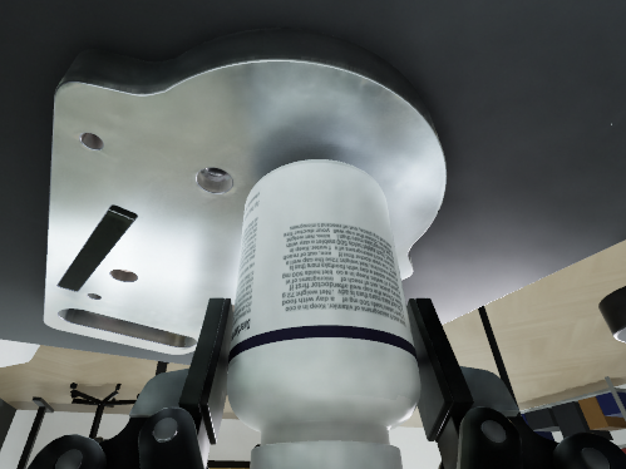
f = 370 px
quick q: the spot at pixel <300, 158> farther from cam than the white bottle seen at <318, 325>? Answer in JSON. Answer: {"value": true}
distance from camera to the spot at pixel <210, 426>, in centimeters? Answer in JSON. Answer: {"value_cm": 9.1}
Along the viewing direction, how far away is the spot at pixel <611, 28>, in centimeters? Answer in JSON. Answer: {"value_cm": 13.0}
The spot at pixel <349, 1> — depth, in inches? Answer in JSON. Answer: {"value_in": 4.6}
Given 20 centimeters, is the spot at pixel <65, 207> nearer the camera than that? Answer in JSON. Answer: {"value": true}
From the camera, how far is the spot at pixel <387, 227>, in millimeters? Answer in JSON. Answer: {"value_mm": 123}
